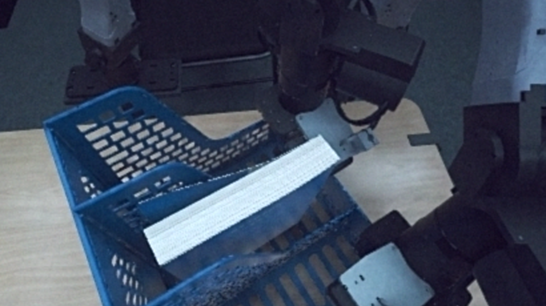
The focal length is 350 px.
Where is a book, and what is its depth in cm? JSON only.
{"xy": [192, 214], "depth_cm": 27.8}
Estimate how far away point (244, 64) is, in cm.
142.4
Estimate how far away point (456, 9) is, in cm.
159.1
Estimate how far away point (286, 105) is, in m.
0.405
